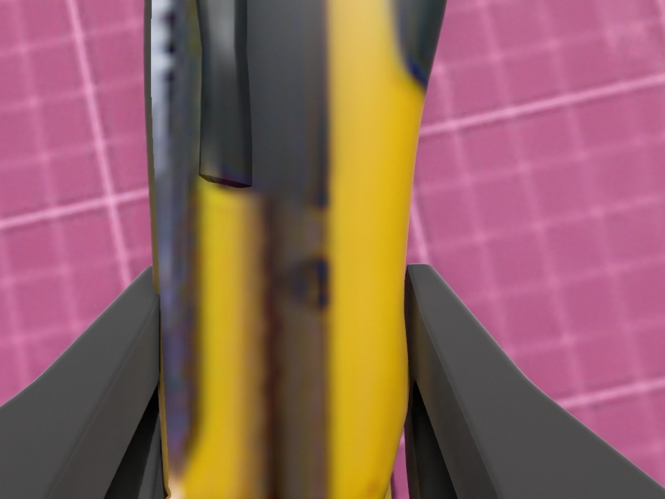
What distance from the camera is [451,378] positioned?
0.086m

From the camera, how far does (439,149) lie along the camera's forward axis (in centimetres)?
16.1

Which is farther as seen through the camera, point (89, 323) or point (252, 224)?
point (89, 323)

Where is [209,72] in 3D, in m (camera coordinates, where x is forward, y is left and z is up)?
(0.104, 0.014, 0.020)

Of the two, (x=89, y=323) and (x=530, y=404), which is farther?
(x=89, y=323)

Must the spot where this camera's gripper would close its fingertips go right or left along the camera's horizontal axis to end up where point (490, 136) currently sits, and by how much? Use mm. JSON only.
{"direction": "right", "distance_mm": 33}

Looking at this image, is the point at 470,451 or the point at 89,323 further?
the point at 89,323

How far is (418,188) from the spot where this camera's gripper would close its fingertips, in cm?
4.8

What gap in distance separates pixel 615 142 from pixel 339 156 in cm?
7.4

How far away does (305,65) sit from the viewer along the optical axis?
4.15 inches

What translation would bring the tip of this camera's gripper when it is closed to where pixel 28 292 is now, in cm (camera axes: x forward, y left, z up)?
(3.9, 4.7, -0.1)

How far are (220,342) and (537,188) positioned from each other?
0.251 feet

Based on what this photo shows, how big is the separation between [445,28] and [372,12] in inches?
2.39

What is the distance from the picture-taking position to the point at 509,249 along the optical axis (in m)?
0.159

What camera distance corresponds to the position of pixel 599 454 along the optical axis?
0.073m

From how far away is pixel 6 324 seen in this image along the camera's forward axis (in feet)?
0.520

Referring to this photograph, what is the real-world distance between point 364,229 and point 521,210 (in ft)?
0.204

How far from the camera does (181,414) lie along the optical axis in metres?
0.103

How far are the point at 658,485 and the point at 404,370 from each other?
3.9cm

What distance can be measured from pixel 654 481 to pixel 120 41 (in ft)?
0.409

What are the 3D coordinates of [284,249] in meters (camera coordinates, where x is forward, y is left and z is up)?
(0.104, 0.005, 0.000)

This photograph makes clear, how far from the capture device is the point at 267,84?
0.105m

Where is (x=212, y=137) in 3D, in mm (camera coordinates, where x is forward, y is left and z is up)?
(104, 13, 12)

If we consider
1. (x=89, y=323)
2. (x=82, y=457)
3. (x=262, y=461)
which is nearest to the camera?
(x=82, y=457)

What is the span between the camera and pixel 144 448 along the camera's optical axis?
0.107 meters

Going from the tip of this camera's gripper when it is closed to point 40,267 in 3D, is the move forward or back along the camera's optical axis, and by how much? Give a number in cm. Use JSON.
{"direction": "forward", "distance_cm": 3.9}

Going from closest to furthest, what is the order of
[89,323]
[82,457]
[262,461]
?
[82,457] → [262,461] → [89,323]
